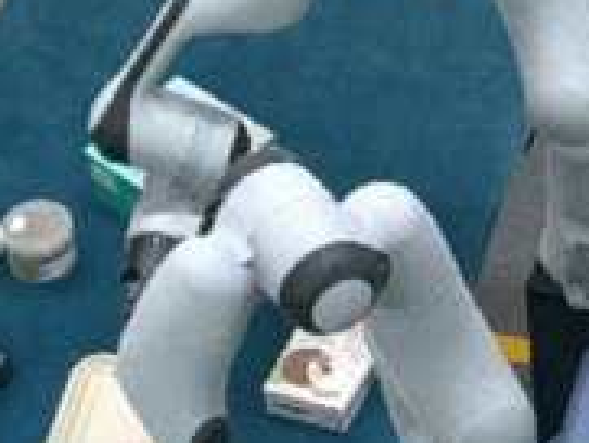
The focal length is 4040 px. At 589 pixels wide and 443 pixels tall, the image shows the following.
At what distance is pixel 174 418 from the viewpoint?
400.1cm

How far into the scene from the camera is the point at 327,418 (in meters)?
4.65

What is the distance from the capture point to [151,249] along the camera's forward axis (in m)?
4.58

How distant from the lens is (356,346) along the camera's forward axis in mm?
4691

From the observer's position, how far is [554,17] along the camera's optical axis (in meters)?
4.47

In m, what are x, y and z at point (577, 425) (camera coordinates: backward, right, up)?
(-4.598, 0.323, -0.232)

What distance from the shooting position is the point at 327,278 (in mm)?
3918

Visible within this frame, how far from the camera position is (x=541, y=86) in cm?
448.2

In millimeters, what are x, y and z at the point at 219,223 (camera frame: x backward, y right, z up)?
(-4009, -74, -2)

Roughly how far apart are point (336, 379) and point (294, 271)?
0.74 m

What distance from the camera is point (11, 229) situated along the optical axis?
4848mm

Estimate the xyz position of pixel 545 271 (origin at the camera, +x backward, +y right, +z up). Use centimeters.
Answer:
(-478.9, 29.8, -6.0)

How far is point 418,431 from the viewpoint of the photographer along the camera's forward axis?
431.0 cm
